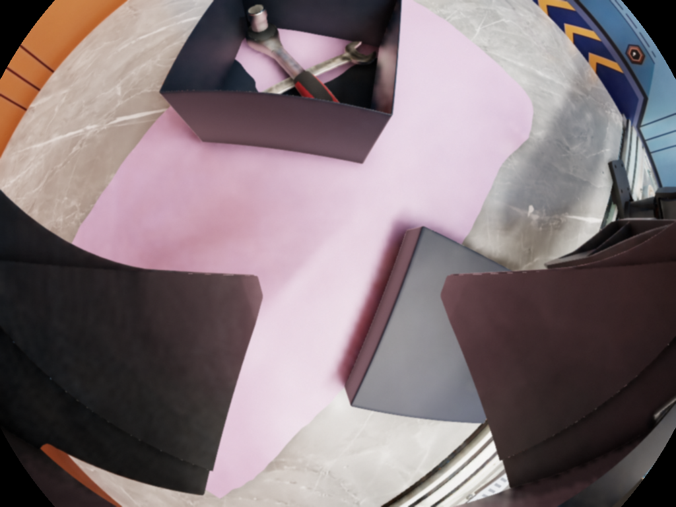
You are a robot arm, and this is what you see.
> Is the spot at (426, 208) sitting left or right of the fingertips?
right
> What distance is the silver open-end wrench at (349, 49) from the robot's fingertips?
202 millimetres
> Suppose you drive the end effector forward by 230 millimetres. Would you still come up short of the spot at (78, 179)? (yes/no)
no
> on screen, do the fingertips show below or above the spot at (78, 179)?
below
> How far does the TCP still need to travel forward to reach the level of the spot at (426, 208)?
100 millimetres
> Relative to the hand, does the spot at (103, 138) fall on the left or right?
left
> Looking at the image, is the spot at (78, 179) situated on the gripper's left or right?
left
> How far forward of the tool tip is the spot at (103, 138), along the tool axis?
121 millimetres
